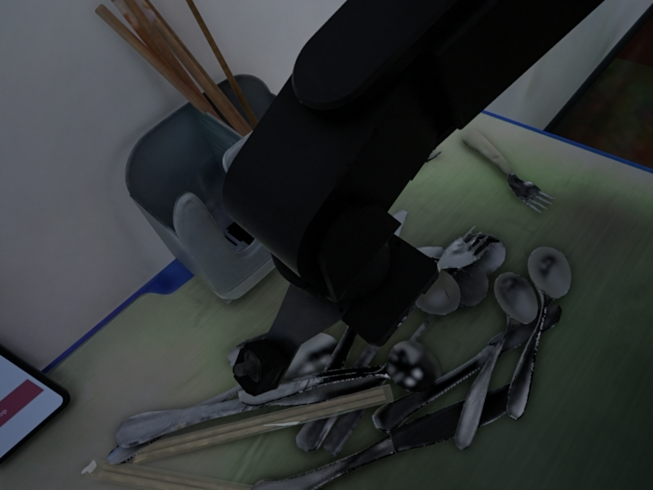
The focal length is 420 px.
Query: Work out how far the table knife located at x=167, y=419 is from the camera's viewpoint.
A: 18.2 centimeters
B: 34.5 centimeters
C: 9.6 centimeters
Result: B
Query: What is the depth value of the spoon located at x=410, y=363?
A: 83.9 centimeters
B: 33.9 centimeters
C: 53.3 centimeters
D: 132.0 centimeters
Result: B
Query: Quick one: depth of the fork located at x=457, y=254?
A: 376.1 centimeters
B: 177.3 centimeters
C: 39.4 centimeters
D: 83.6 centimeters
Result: C
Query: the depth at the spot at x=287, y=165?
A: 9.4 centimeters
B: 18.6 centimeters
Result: B
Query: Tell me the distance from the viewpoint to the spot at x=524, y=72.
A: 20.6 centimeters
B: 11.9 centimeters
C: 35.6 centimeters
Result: A
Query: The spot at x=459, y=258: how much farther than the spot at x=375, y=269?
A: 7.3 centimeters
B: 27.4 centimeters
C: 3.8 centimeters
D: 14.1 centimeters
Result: D
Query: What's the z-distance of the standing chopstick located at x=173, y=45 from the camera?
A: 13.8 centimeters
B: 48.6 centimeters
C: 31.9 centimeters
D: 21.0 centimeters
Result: C
